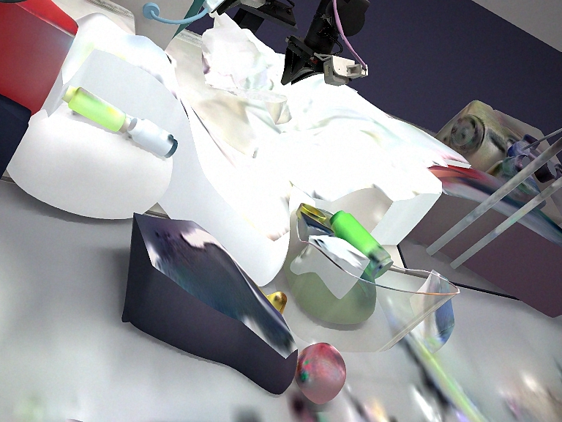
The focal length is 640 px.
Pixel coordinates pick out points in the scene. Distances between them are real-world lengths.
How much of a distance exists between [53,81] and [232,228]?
33.6cm

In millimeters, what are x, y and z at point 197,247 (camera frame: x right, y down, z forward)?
(-122, 53, 946)

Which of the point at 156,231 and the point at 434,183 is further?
the point at 434,183

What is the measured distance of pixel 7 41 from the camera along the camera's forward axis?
810 mm

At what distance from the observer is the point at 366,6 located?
111.0cm

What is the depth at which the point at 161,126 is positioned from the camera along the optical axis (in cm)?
98.7

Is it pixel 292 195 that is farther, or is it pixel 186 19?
pixel 292 195

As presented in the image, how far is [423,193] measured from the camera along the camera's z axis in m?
1.244

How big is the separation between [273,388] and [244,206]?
283 mm

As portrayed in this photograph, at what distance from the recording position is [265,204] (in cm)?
106.5

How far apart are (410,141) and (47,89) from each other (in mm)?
775

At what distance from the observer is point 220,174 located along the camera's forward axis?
102.1 cm

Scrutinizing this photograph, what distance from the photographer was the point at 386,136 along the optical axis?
1.350 meters

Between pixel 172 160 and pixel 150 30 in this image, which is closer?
pixel 172 160

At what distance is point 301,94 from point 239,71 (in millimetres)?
257

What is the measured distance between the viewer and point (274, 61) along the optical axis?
53.78 inches

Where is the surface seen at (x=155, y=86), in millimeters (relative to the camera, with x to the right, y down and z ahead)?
(-189, -187, 968)

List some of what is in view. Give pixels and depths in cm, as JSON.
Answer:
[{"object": "yellow-green thread spool", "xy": [94, 103], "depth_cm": 87.3}, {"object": "clear plastic bin", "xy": [365, 324], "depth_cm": 103.1}, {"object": "white thread spool", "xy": [156, 136], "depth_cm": 91.5}]
